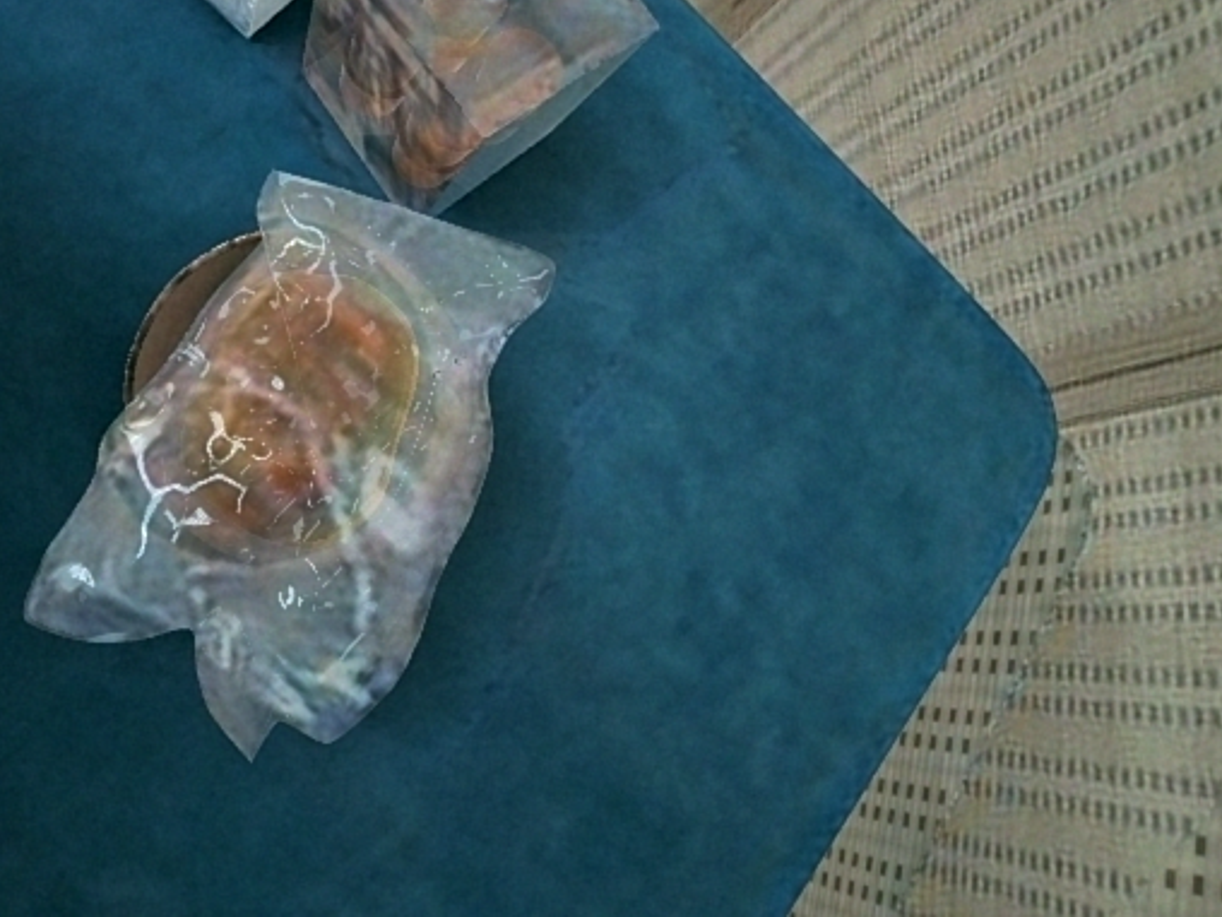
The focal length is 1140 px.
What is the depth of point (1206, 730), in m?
0.695
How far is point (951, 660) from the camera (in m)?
0.925
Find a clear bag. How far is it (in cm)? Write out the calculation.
Position in the image: (292, 439)
Endpoints: (197, 666), (423, 214)
Apparent size = sqrt((423 - 197)^2 + (666 - 214)^2) = 505 px
Actual size ≈ 15.9 cm
Distance = focal length * actual size / apparent size = 1140 * 15.9 / 505 = 35.9 cm
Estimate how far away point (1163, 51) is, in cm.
80.0
